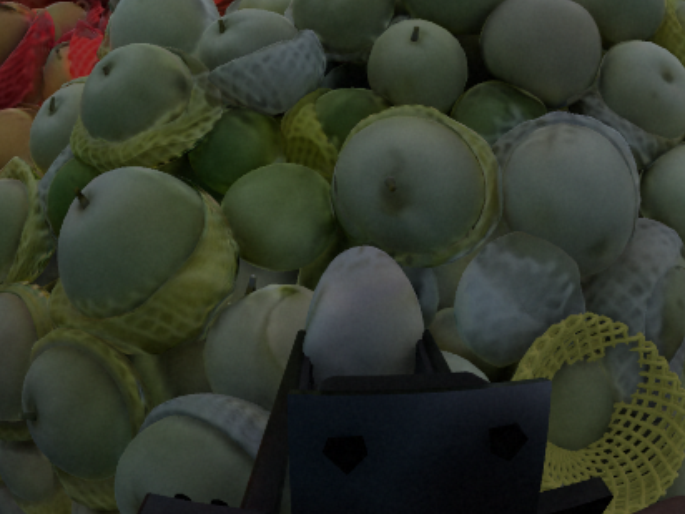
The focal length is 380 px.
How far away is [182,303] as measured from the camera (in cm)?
18.3

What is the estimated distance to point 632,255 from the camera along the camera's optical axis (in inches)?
7.31

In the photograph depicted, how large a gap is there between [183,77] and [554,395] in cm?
31.8

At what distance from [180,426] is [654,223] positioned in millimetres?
292

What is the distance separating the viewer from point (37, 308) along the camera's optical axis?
197 mm

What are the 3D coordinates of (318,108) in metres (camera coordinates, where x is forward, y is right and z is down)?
(0.264, -0.018, -0.108)

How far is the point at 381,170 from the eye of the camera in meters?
0.19

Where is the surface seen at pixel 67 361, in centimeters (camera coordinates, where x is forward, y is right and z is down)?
(15.7, -14.2, 5.5)

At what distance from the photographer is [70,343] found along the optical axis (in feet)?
0.56

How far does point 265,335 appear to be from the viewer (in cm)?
18.3

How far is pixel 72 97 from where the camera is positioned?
0.832 ft

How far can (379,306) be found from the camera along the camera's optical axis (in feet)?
0.43

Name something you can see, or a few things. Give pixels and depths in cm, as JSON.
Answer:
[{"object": "green fruit", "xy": [10, 217], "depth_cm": 21.0}, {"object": "yellow foam net sleeve", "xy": [537, 356], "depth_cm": 16.4}]

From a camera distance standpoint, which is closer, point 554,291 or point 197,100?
point 554,291

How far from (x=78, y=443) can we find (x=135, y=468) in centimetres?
5.2

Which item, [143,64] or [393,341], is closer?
[393,341]

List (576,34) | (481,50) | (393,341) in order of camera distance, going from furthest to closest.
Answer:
(481,50)
(576,34)
(393,341)

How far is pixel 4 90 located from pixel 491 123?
506mm
